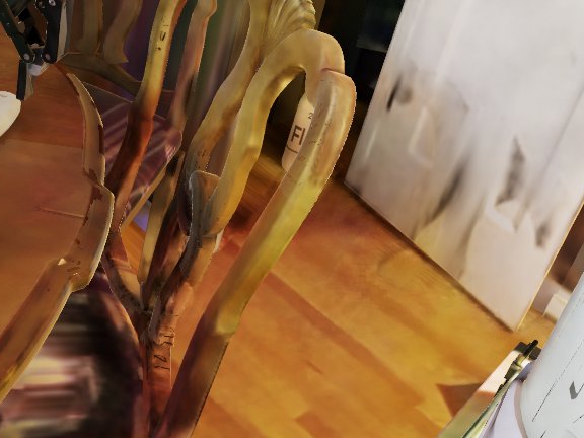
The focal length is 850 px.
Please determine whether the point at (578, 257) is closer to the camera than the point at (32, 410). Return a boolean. false
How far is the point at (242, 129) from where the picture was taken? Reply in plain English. Approximately 850mm.
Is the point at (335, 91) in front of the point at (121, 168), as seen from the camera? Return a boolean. true
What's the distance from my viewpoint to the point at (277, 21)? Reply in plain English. Estimated at 843mm.
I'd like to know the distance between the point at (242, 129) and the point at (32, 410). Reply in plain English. Straight line: 375mm.
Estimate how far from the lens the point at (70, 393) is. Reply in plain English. Looks like 937mm.
